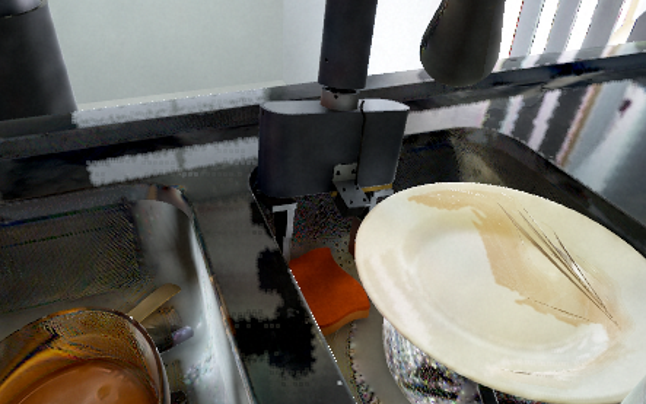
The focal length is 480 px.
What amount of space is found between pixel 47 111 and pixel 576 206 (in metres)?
0.704

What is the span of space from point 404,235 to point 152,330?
283 millimetres

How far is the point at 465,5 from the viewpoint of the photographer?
0.242 meters

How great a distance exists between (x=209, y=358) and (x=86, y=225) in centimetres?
17.6

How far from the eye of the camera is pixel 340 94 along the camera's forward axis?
454mm

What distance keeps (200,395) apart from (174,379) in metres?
0.033

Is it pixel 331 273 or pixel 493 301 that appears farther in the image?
pixel 331 273

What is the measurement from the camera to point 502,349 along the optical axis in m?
0.358

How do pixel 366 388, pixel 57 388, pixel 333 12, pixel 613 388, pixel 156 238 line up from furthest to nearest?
pixel 156 238 → pixel 366 388 → pixel 333 12 → pixel 57 388 → pixel 613 388

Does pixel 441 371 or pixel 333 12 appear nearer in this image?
pixel 441 371

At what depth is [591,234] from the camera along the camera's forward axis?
47.0cm

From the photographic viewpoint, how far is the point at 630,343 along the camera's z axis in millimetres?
363

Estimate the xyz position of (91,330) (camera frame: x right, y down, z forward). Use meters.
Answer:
(-0.186, 0.103, 0.384)

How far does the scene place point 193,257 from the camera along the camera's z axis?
484mm

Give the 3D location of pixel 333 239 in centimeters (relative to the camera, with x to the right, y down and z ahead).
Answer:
(1.3, 4.8, 61.4)

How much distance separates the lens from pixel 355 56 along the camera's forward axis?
0.436m

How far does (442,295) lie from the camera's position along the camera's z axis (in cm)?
40.7
